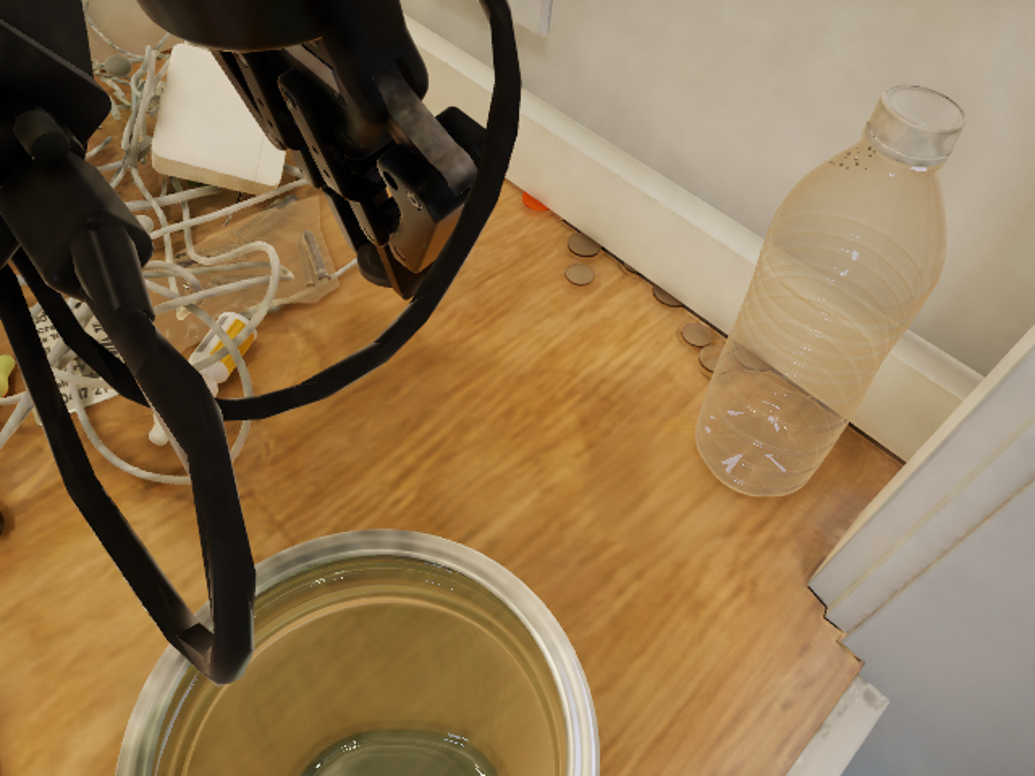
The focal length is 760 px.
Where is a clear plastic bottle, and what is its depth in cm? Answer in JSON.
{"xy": [864, 212], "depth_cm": 25.2}
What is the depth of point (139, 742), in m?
0.135
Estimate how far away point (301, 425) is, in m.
0.375
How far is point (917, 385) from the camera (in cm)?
36.5
